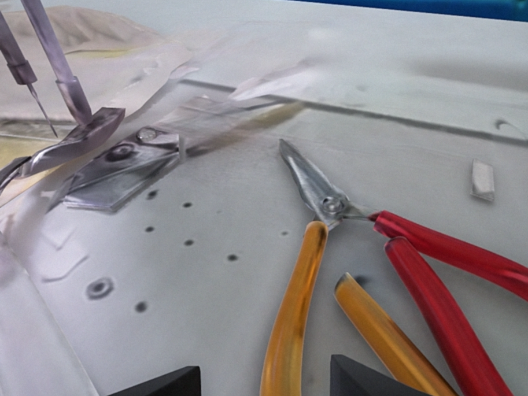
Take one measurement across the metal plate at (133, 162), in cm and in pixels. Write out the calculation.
Actual span ≈ 6.4 cm
Opposite edges: (71, 206), (176, 133)
Span in the image = √((176 - 71)² + (206 - 133)²) = 128 px
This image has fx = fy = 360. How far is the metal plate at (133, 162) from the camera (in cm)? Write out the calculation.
Distance from the camera = focal length · actual span / span in the image = 360 · 6.4 / 128 = 18.0 cm
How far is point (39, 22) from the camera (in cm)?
15.1
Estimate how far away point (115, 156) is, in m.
0.176
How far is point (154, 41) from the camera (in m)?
0.288
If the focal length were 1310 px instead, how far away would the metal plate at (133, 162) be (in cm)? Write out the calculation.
Distance from the camera = focal length · actual span / span in the image = 1310 · 6.4 / 128 = 65.5 cm
